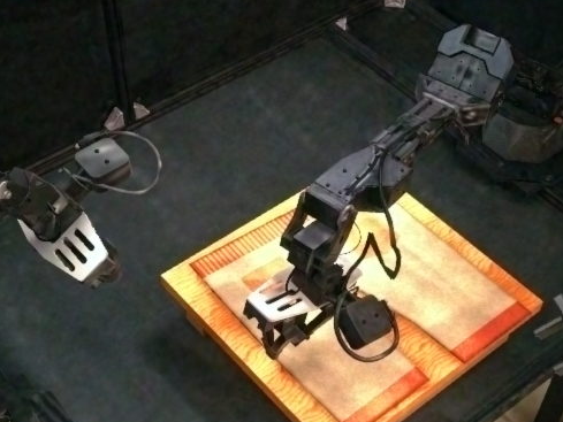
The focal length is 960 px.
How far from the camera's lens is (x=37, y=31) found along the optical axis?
1.431m

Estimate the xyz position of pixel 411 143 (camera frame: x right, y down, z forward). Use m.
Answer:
(0.146, -0.076, 1.086)

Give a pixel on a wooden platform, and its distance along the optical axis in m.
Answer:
(295, 405), 1.133 m

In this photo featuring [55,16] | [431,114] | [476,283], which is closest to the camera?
[431,114]

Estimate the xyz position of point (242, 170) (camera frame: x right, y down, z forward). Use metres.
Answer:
(-0.062, -0.064, 1.530)

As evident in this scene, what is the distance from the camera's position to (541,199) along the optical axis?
1498 mm

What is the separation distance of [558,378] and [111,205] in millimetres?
966

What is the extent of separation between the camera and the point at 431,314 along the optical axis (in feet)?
4.008

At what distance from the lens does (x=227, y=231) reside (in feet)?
4.730

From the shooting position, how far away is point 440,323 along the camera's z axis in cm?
121.2

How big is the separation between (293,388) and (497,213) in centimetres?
50.1

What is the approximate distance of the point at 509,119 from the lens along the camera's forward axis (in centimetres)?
146.3

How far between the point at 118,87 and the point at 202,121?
0.155 metres

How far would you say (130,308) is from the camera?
1.341 metres

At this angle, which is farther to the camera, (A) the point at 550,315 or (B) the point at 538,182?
(B) the point at 538,182

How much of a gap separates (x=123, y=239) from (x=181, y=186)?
13.6 centimetres

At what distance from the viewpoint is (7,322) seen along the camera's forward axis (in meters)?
1.322
